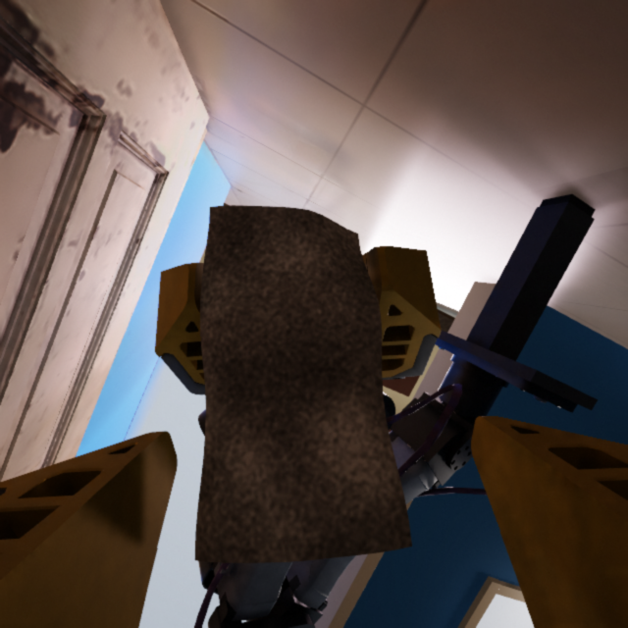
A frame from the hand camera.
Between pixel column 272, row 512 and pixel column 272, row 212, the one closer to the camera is pixel column 272, row 512.
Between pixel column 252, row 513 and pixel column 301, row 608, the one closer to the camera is pixel column 252, row 513.
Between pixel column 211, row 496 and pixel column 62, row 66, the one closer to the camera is pixel column 211, row 496.
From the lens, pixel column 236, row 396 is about 8.9 centimeters away.
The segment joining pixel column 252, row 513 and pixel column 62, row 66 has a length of 35.8 centimeters.
